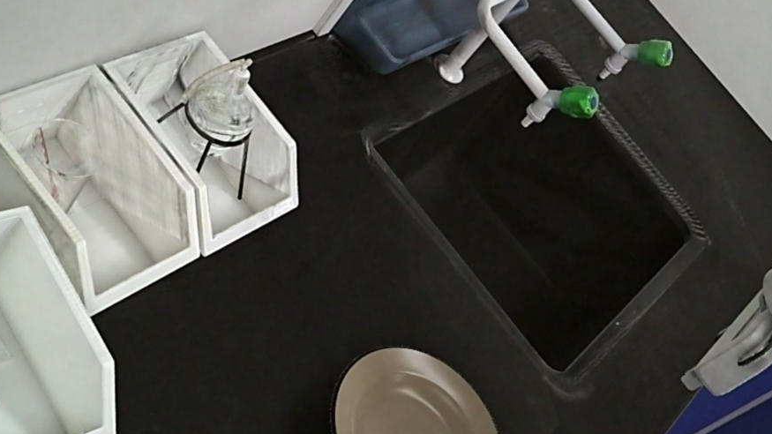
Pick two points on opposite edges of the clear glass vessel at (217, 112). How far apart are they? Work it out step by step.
True size ≈ 7.7 cm
Opposite edges: (214, 67), (219, 140)
Apparent size = √((219 - 214)² + (140 - 67)²) = 73 px
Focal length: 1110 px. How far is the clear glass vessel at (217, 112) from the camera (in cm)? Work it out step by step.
Depth = focal length × true size / apparent size = 1110 × 7.7 / 73 = 117.1 cm
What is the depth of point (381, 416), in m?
1.25
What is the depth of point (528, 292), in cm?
205.5
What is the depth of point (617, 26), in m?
2.10
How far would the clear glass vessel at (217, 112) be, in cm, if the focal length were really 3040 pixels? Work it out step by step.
Depth = focal length × true size / apparent size = 3040 × 7.7 / 73 = 320.7 cm
